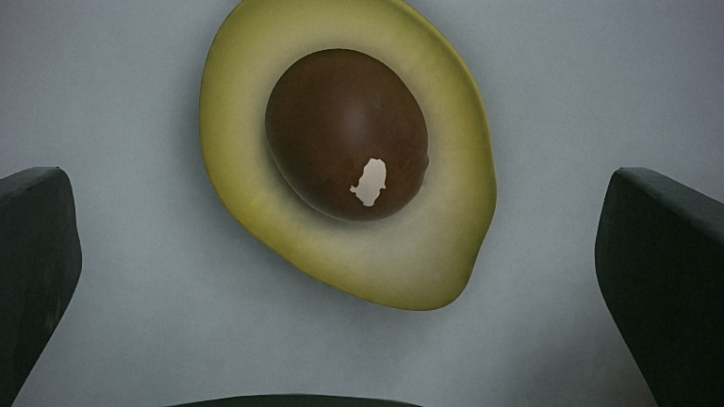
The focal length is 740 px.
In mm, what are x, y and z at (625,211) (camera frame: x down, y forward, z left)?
(1, 123, -44)

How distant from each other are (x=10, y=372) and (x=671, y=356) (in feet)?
0.326

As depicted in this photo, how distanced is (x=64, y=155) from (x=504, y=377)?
0.150 meters

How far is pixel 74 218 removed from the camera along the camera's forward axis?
0.443ft

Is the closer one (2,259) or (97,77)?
(2,259)

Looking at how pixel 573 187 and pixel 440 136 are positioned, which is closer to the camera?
pixel 440 136

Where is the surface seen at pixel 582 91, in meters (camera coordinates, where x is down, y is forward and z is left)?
(-0.029, 0.195, -0.058)

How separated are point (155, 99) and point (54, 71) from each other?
27mm

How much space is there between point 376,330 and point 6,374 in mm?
133

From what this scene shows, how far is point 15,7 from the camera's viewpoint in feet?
0.621

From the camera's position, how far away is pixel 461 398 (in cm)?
24.2

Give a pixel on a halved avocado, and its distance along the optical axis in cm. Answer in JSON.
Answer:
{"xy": [323, 149], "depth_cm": 14.9}

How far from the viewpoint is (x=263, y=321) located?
0.231m

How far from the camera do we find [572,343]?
23.1cm

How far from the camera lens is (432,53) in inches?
6.15

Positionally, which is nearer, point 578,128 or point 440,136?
point 440,136

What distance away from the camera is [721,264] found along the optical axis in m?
0.094

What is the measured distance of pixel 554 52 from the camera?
7.50 inches
